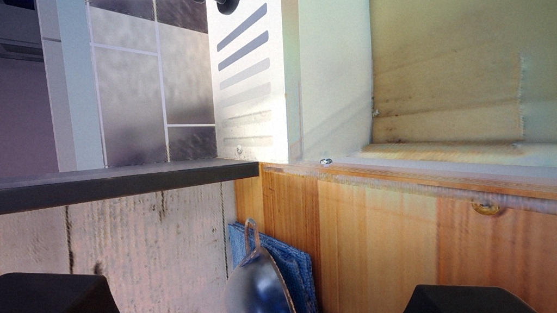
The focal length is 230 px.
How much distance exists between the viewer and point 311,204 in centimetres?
13.8

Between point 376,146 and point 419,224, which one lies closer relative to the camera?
point 419,224

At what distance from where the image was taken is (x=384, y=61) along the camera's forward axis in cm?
19.7

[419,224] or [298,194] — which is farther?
[298,194]

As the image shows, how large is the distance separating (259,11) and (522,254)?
0.182 m

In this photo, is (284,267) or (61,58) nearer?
(284,267)

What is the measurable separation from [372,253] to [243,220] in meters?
0.128

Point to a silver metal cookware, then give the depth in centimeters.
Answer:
[257,280], 12.8 centimeters

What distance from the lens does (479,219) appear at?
0.076 metres

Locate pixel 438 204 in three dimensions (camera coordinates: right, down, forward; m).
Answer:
(0.059, 0.018, 0.085)

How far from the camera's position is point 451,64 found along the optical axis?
160 millimetres

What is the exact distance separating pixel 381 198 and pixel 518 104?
115 millimetres

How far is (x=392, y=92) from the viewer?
0.193 meters

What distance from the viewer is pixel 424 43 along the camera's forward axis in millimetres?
173

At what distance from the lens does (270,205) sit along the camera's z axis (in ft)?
0.565

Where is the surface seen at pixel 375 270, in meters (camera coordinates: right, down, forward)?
(0.045, 0.054, 0.108)

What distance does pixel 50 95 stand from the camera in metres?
0.599

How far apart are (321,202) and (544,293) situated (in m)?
0.084
